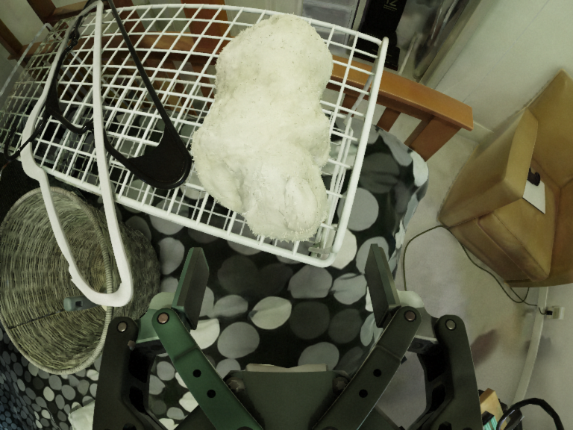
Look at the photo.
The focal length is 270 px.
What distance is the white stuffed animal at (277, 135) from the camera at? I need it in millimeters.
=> 148 mm from the camera.
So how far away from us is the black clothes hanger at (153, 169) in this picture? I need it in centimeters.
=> Depth: 21.0 cm.
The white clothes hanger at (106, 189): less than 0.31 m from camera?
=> Yep
